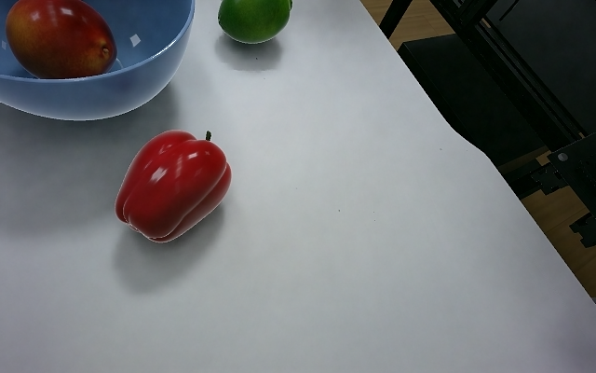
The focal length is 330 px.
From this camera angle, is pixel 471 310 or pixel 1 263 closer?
pixel 1 263

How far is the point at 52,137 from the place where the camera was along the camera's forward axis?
11.75 inches

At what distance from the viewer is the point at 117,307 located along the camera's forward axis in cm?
25.5

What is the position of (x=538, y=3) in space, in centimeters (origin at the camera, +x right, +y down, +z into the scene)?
(45.5, -34.6, 62.3)

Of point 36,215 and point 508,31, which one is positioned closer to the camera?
point 36,215

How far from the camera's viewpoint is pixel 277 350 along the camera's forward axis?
10.66 inches

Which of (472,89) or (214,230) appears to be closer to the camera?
(214,230)

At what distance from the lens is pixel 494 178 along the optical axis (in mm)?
422

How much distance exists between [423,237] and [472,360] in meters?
0.121

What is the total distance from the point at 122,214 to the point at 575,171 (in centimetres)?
47.3

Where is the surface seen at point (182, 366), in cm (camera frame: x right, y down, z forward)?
(-8.7, 13.6, 24.9)

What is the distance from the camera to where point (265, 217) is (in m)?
0.318

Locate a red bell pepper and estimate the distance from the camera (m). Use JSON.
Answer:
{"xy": [188, 168], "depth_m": 0.237}

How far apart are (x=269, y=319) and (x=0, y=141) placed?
27.8 centimetres

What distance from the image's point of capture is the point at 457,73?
34.19 inches

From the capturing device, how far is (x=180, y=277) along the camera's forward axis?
275 millimetres

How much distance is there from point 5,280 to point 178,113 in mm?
199

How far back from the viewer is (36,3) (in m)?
0.257
